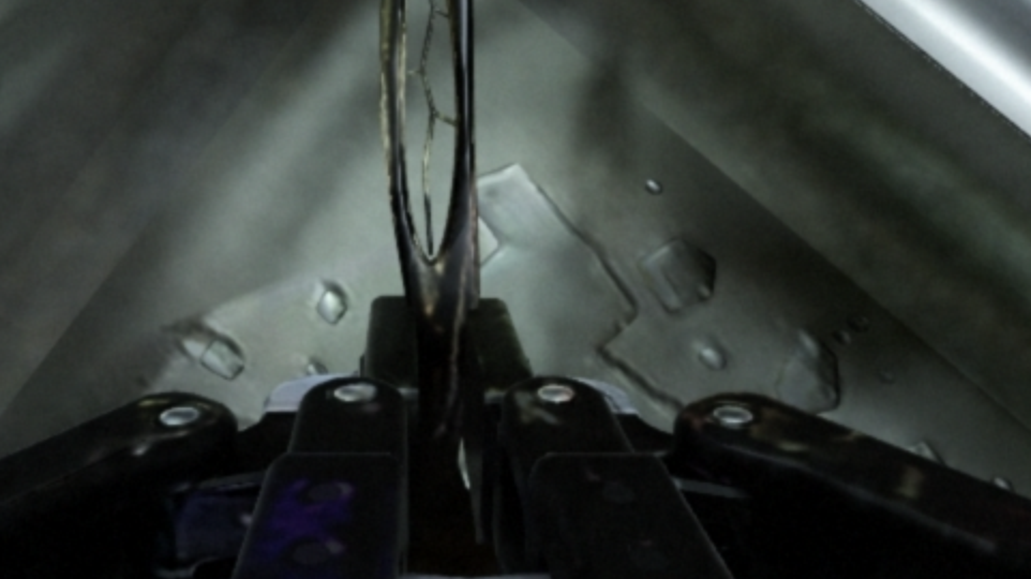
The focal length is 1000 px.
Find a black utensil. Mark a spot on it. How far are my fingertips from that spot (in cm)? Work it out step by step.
Where the fingertips would meet: at (437, 354), depth ≈ 15.8 cm
Black utensil: at (425, 292), depth ≈ 14.7 cm
Forward = object depth - fingertip depth = 14.7 - 15.8 = -1.1 cm
Right of the fingertips ≈ -0.2 cm
Down from the fingertips ≈ -1.0 cm
Straight-line distance = √(forward² + right² + down²) = √((-1.1)² + (-0.2)² + (-1.0)²) = 1.5 cm
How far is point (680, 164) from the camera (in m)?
0.246
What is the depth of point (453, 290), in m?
0.147
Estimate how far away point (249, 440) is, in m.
0.112
